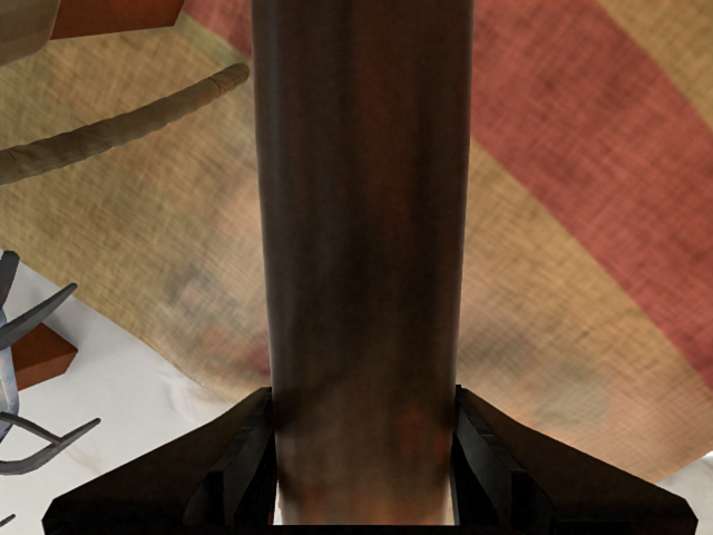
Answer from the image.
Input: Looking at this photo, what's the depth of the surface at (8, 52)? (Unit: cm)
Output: 19.6 centimetres
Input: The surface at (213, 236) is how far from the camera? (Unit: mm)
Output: 368 millimetres
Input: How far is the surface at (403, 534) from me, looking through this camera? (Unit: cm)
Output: 9.7 centimetres
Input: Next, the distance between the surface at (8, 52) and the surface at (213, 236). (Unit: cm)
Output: 18.0 centimetres
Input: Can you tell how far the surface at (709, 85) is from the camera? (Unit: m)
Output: 0.248 metres
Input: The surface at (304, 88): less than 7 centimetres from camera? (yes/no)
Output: No
